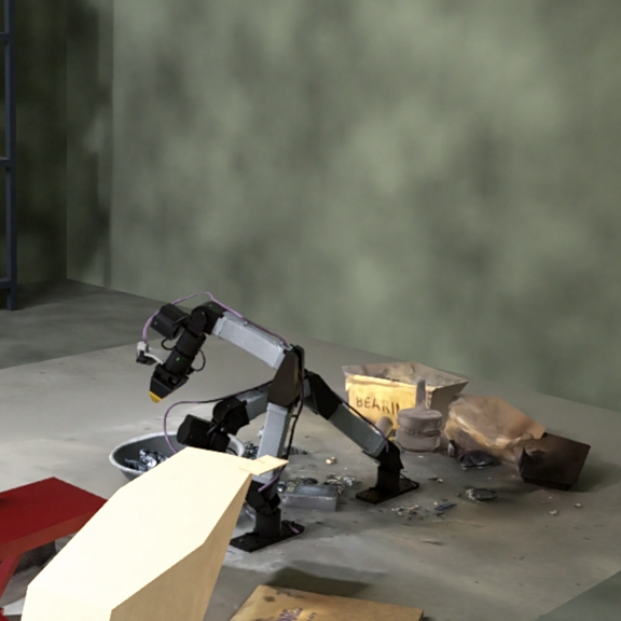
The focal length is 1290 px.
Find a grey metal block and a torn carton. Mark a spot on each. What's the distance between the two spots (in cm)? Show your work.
Grey metal block: at (301, 493), depth ≈ 330.9 cm
Torn carton: at (474, 419), depth ≈ 382.7 cm
Offset across the image ≈ 50.8 cm
Depth offset = 382.7 - 330.9 = 51.8 cm
Total distance = √(offset across the image² + depth offset²) = √(50.8² + 51.8²) = 72.6 cm
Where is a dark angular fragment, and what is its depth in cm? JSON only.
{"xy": [559, 470], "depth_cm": 355.8}
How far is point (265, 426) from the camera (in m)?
3.01
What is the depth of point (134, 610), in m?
2.10
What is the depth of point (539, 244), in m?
4.43
